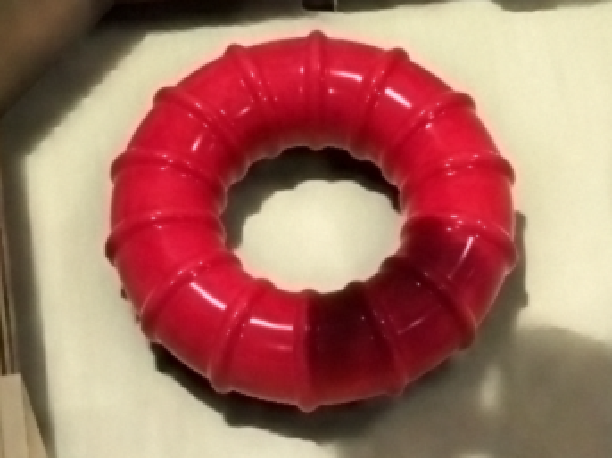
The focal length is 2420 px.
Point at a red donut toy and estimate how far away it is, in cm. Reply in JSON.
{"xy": [438, 188], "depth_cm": 55.4}
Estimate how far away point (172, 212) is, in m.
0.55
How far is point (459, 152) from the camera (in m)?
0.56
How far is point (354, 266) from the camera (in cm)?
57.4
